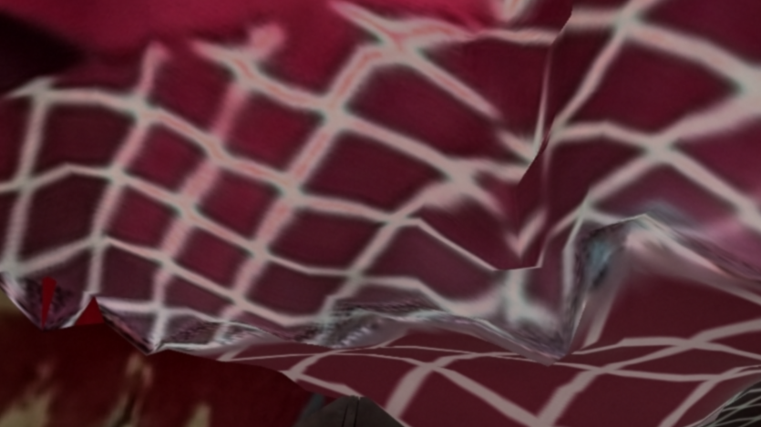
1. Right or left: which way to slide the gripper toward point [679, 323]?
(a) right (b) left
a
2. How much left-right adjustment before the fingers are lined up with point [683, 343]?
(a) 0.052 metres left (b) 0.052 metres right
b
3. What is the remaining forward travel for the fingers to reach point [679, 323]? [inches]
0.3 inches.
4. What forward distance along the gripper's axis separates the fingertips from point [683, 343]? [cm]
1.2 centimetres.
